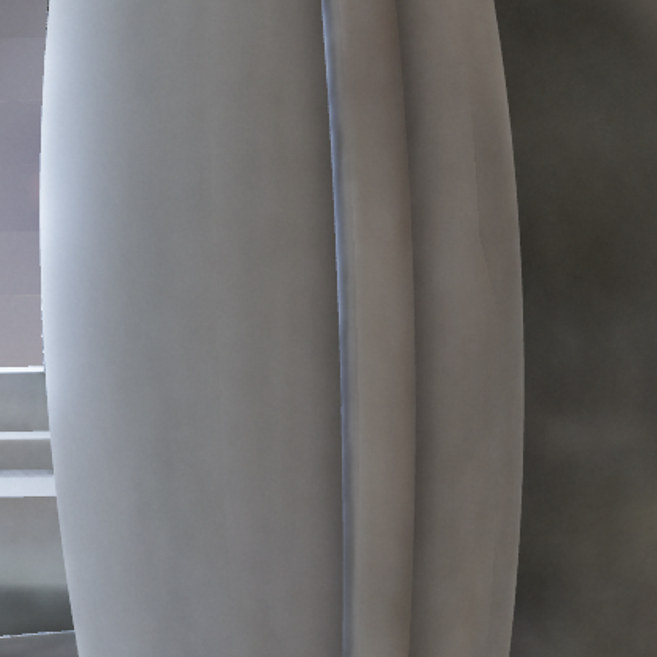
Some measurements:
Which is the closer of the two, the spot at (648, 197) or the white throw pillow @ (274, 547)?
the white throw pillow @ (274, 547)

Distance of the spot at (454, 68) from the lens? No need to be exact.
0.06 m

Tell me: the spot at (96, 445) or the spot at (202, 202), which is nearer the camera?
the spot at (202, 202)

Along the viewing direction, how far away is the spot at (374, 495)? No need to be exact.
0.06 m

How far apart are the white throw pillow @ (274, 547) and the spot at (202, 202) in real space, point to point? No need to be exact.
0.03 m

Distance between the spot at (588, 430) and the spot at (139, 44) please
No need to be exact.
0.16 m

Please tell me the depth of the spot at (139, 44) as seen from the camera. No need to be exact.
0.07 m

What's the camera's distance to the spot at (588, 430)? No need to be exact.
0.19 m

